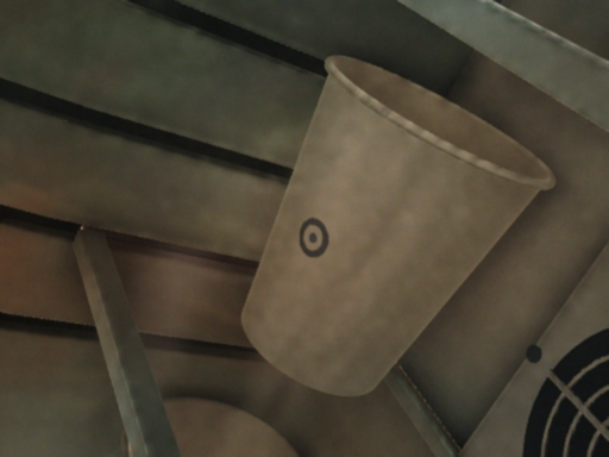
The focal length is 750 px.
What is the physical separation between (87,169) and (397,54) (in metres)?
0.11

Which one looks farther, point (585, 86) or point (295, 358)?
point (295, 358)

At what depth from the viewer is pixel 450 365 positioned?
9.91 inches

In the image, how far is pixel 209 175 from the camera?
257 mm

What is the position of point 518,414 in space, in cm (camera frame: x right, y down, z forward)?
(6.2, 5.4, 21.7)

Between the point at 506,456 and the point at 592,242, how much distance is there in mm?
67

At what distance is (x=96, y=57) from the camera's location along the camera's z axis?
0.727 ft

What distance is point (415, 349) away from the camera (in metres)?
0.27

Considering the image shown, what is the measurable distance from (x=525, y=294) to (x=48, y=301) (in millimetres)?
159

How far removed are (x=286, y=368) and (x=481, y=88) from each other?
120 mm

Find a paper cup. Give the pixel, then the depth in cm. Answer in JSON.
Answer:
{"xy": [384, 156], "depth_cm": 19.5}

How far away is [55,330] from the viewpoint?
0.887ft

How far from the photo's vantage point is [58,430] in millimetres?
292

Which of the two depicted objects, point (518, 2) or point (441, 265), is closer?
point (441, 265)

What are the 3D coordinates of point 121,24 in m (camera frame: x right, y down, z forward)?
(-0.053, -0.059, 0.219)

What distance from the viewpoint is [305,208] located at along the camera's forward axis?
215 millimetres

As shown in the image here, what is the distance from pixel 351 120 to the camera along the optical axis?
200 mm

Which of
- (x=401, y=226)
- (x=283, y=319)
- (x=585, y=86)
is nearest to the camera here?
(x=585, y=86)
